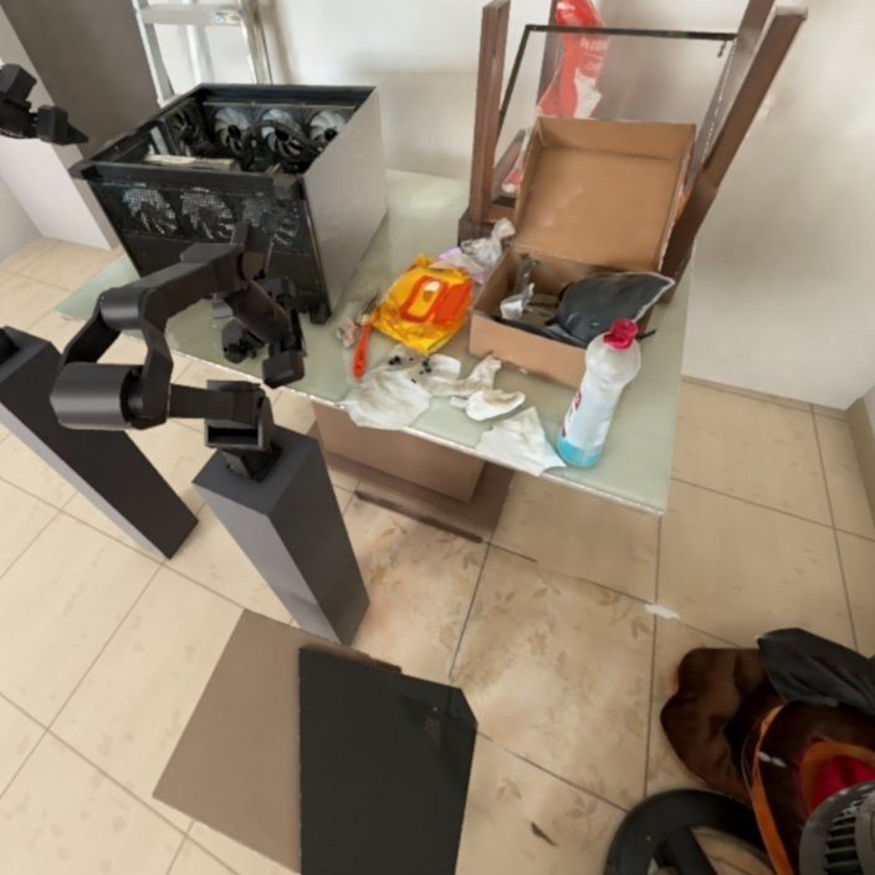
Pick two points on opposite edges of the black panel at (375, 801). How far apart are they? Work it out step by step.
Real size ≈ 25.5 cm
Edge pixels: (299, 789), (464, 815)
Size in the image = √((464 - 299)² + (815 - 789)²) = 167 px
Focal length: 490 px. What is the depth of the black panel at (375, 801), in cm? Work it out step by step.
Distance from the camera = focal length × real size / size in the image = 490 × 25.5 / 167 = 74.8 cm
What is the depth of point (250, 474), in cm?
71.3
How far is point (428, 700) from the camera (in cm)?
82.6
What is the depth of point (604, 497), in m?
0.673
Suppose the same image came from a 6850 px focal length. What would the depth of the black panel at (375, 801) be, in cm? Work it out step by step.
Distance from the camera = focal length × real size / size in the image = 6850 × 25.5 / 167 = 1046.0 cm
